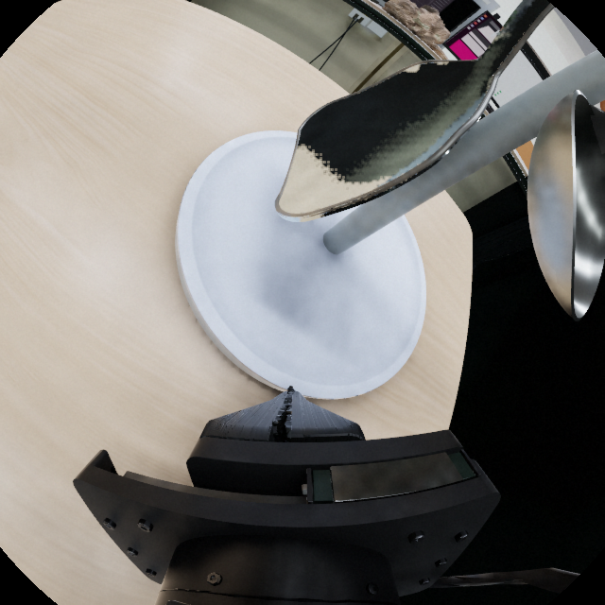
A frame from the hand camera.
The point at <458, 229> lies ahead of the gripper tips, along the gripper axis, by twenty-two centimetres.
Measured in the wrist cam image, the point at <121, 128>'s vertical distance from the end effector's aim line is eighteen centimetres up.
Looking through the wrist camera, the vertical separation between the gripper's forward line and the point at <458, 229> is twelve centimetres up.
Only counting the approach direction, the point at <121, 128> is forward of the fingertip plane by two centimetres.
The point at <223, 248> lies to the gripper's left.
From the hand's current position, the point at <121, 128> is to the left.
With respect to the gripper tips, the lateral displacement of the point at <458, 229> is twenty-three centimetres right.
